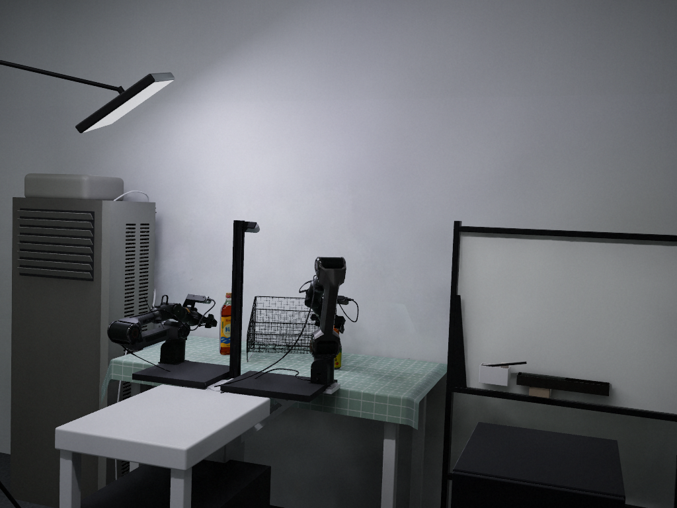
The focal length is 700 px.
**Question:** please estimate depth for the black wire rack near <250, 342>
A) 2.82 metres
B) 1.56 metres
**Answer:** A)

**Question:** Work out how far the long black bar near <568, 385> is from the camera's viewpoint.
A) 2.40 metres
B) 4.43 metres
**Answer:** A)

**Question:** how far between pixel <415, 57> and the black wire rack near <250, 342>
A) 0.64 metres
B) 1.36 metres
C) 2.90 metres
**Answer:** B)

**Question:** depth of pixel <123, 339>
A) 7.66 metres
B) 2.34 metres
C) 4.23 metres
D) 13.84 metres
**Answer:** B)

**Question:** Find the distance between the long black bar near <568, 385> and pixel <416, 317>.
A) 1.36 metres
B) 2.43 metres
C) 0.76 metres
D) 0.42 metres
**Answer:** C)

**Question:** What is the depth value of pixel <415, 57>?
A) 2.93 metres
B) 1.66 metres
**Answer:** A)

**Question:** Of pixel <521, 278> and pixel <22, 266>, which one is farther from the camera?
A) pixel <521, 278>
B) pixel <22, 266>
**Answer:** B)

